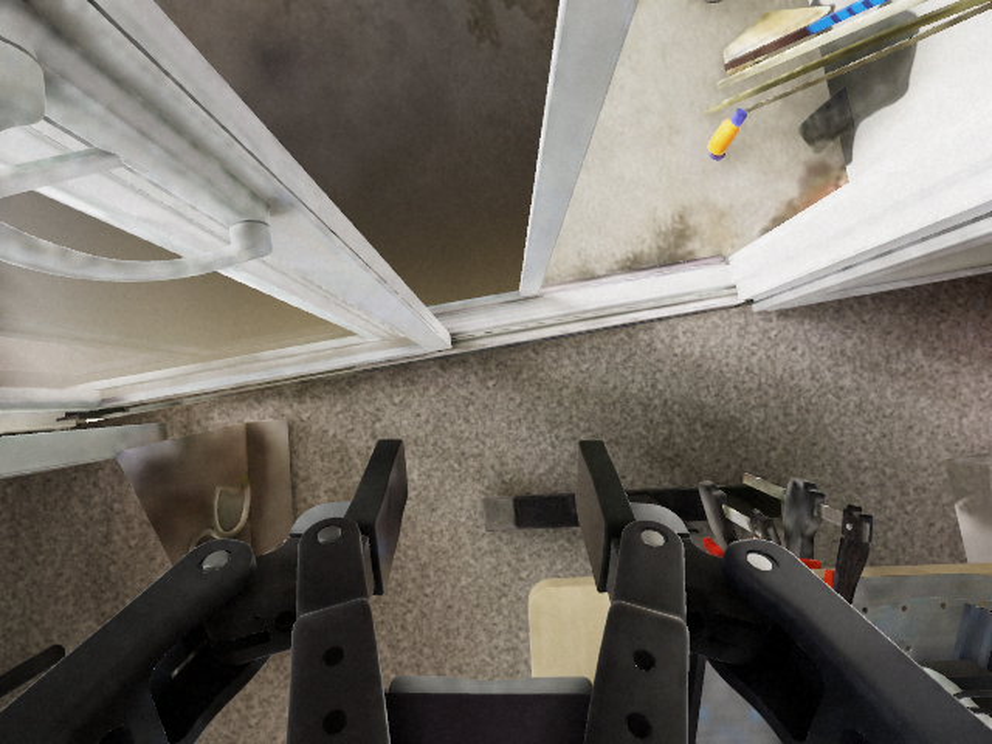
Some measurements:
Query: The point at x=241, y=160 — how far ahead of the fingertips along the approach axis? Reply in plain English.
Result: Counting only the direction the gripper points, the point at x=241, y=160 is ahead of the jaw tips by 14.1 centimeters.
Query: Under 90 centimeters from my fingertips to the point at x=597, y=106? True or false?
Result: True
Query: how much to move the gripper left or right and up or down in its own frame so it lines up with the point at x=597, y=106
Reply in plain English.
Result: To line the gripper up with the point at x=597, y=106 in its own frame, it should move 9.2 centimeters to the right and 14.4 centimeters up.
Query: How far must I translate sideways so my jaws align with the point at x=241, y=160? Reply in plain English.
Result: The sideways correction needed to align the end effector with the point at x=241, y=160 is 13.1 centimeters to the left.
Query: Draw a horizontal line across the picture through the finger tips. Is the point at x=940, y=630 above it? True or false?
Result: False.
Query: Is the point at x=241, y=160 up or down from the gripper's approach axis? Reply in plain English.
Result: To aim directly at the point at x=241, y=160, the end effector must shift, in its own frame, up.
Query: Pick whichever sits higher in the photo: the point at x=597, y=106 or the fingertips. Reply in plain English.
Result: In the photo, the point at x=597, y=106 appears higher than the fingertips.
